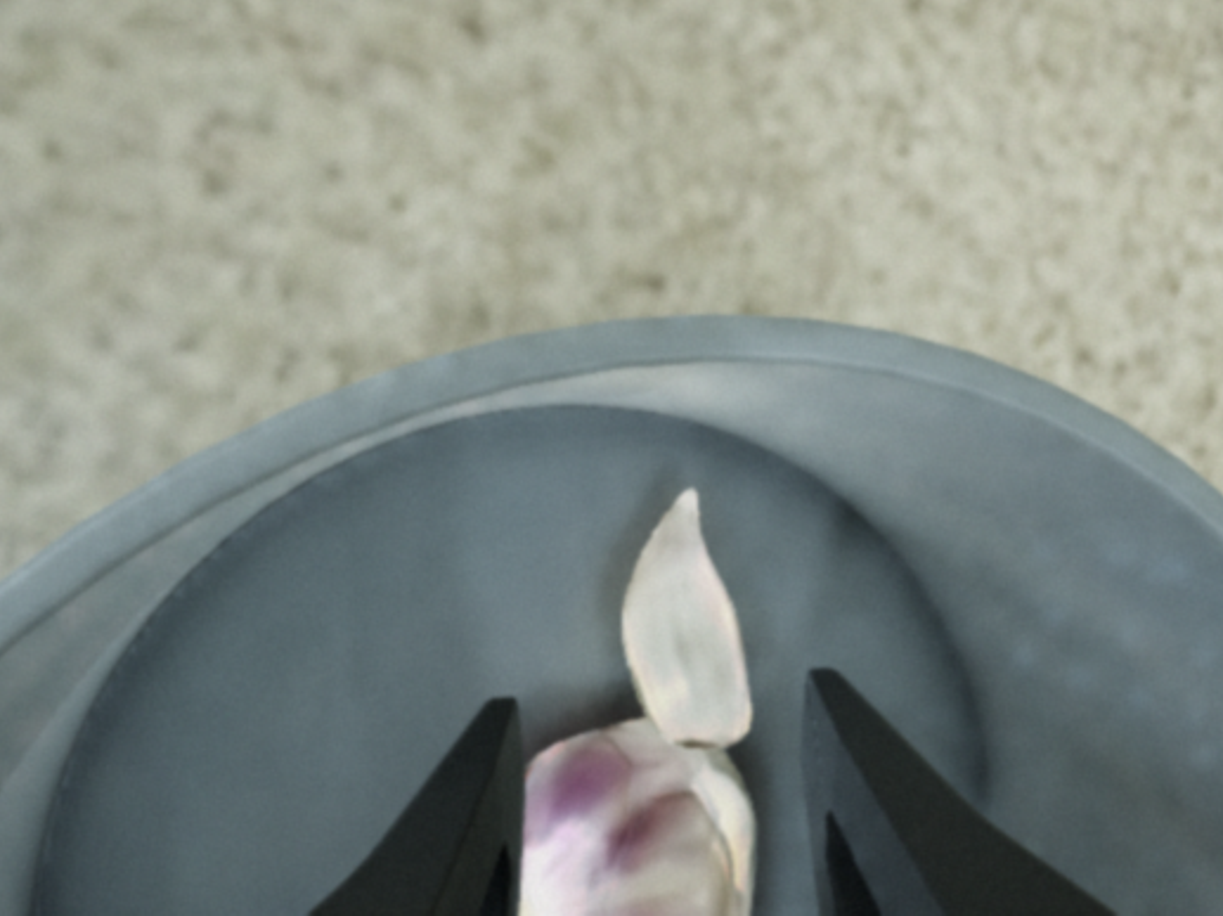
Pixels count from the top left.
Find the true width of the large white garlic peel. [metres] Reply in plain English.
roughly 0.019 m
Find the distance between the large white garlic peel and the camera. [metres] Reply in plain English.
The large white garlic peel sits about 0.165 m away.
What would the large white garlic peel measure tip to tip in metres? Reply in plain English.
Best guess, 0.036 m.
